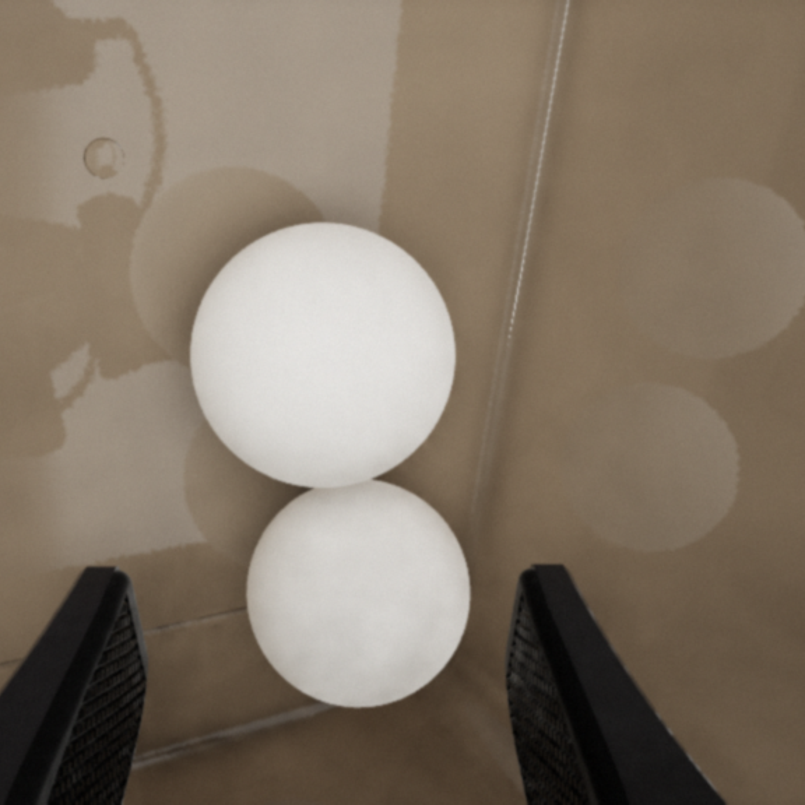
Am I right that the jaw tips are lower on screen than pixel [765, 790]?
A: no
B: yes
A: no
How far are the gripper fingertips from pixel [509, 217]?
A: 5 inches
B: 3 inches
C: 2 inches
B: 3 inches
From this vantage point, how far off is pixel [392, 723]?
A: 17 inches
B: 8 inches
B: 8 inches
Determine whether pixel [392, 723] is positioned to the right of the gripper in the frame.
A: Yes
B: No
A: Yes
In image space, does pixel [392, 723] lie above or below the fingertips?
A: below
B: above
A: below
